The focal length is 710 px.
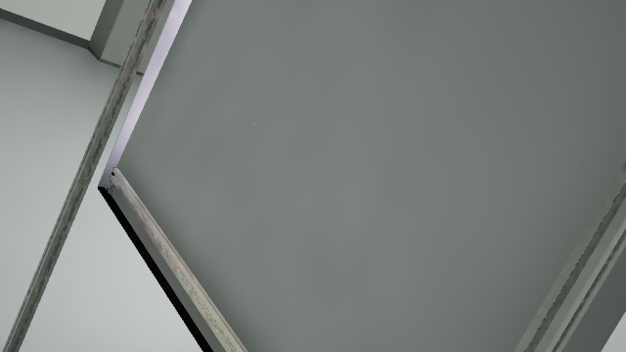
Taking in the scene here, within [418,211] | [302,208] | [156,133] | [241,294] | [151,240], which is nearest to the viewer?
[418,211]

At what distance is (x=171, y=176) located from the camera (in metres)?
1.53

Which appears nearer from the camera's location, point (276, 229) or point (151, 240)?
point (276, 229)

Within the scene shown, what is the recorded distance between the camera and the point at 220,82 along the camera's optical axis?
146.9cm

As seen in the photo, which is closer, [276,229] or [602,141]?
[602,141]

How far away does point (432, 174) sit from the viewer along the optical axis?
0.95 m

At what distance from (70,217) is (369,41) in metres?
0.96

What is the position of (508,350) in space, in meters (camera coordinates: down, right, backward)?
(0.195, 0.218, -0.795)

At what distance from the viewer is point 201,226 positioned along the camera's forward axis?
54.52 inches

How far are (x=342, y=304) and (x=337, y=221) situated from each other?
0.13 m

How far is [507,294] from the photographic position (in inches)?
32.04

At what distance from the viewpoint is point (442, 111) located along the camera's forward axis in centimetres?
96.2

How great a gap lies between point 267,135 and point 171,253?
335 mm

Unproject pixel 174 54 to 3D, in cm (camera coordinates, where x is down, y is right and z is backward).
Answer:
(-28.7, -32.6, -167.7)

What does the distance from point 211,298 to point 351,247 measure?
0.37 metres

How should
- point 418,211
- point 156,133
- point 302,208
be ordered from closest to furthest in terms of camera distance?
point 418,211 < point 302,208 < point 156,133

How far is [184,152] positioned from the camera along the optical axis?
4.966 ft

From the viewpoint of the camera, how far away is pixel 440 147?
95.0 cm

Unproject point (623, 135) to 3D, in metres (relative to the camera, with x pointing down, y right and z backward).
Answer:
(-0.043, 0.326, -0.748)

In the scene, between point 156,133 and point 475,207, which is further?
point 156,133

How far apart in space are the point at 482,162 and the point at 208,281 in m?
0.63

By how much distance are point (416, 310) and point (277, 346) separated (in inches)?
11.75

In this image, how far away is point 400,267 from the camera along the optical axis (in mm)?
956
